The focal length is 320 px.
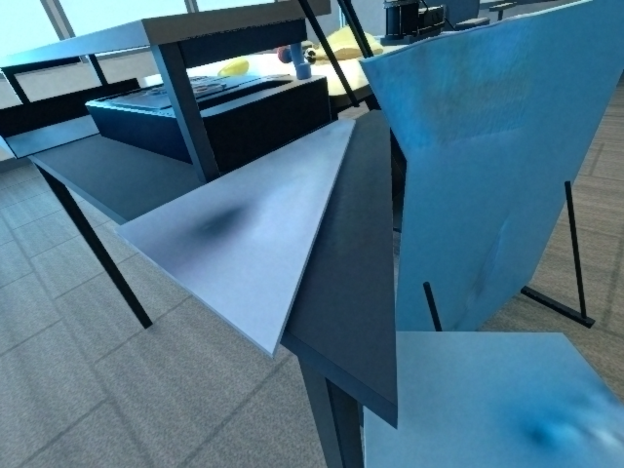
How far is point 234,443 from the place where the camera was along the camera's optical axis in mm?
778

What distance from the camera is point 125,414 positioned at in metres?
0.88

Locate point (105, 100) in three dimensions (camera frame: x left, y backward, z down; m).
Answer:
(0.330, -0.510, -0.213)

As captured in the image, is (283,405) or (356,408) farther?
(283,405)

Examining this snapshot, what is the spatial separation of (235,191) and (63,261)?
5.693 feet

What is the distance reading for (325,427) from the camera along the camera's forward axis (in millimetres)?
274

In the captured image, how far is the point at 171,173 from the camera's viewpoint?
0.34m

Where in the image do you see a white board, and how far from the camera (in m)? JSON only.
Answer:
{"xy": [258, 234], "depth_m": 0.211}

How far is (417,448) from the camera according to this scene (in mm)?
129

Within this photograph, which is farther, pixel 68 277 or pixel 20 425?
pixel 68 277

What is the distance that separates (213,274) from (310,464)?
0.73 m

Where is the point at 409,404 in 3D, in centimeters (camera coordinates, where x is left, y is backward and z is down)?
(-4.4, -14.4, 7.7)

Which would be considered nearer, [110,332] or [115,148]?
[115,148]

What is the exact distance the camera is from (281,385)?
0.88 meters

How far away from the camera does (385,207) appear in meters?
0.23

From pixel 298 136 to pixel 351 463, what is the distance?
1.156 ft

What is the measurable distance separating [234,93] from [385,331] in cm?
35.1

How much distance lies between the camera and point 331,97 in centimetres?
40.8
